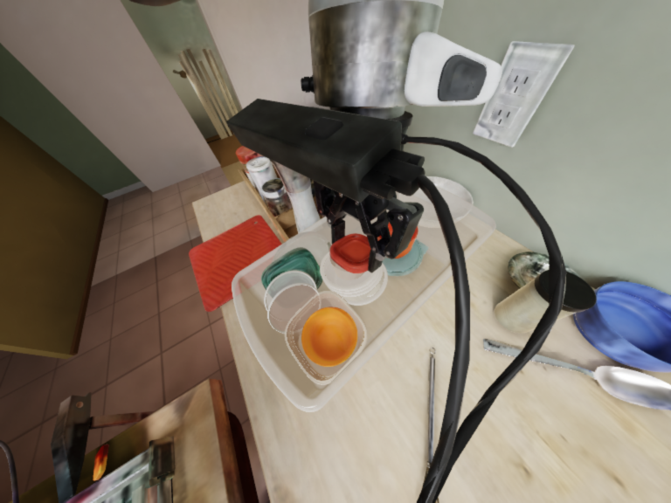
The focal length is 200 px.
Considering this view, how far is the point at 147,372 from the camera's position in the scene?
116.3 centimetres

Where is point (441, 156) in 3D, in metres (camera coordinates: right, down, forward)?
(0.228, -0.204, 0.424)

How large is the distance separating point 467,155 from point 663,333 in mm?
416

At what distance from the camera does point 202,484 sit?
10.52 inches

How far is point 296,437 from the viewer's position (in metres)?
0.248

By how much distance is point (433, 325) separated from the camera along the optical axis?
12.12 inches

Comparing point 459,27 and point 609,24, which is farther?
point 459,27

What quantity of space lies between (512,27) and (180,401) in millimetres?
729

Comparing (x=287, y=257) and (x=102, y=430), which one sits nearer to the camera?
(x=287, y=257)

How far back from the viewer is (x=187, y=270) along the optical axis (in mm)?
1590

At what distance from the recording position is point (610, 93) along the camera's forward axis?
0.220m

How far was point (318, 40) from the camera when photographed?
4.95 inches

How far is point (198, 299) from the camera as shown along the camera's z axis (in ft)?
4.659

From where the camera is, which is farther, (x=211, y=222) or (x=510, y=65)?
(x=211, y=222)

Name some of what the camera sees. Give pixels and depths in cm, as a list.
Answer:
- spoon [615,382]: 24.3 cm
- green lid [296,255]: 30.0 cm
- small metal whisk [430,443]: 22.4 cm
- small orange bowl [324,334]: 30.6 cm
- red lid [356,244]: 29.4 cm

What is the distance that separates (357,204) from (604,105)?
0.310 metres

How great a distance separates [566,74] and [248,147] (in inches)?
14.96

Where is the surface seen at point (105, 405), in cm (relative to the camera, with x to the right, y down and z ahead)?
(-126.5, 84.7, 108.4)
